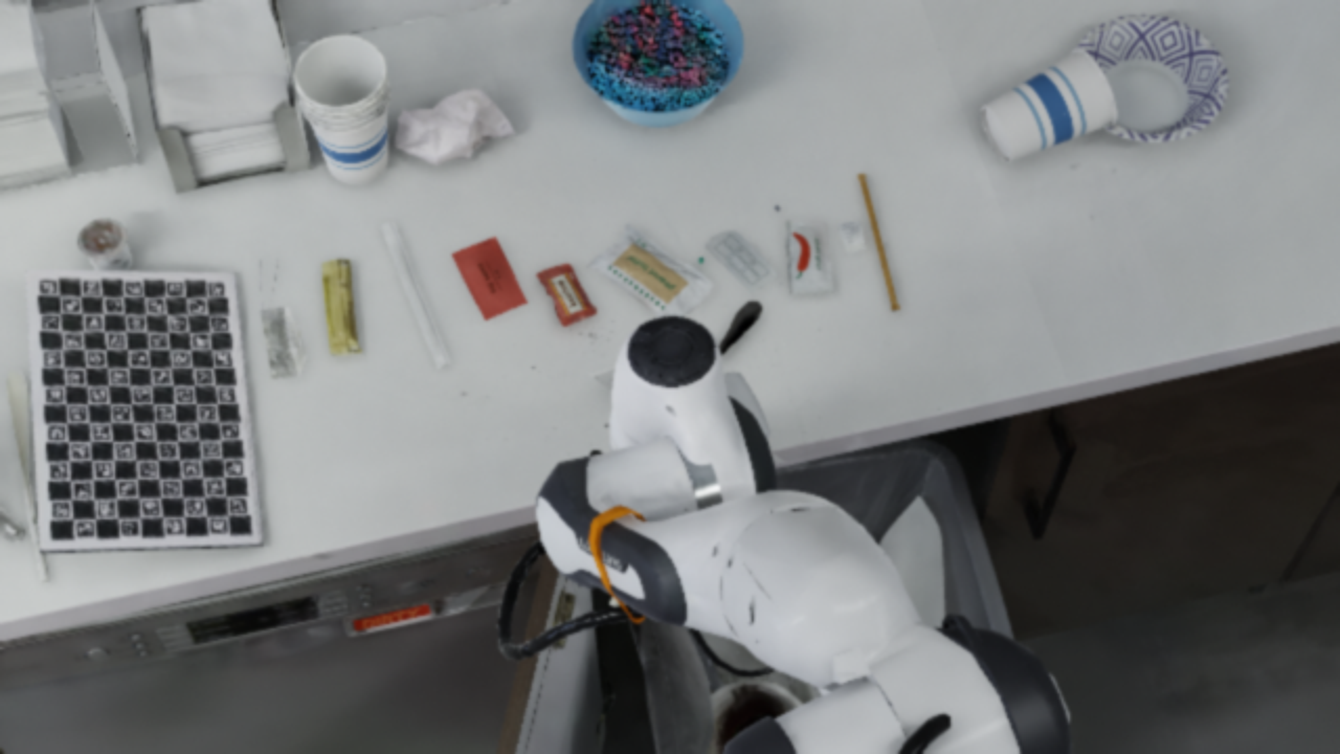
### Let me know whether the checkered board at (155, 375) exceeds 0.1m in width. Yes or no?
Yes.

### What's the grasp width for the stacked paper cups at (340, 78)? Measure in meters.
0.09

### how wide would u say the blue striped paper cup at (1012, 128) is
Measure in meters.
0.07

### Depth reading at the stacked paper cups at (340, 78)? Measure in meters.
2.12

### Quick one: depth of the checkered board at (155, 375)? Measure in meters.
2.03

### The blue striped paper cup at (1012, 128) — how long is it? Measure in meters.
0.13

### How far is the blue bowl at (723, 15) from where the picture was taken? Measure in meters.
2.21

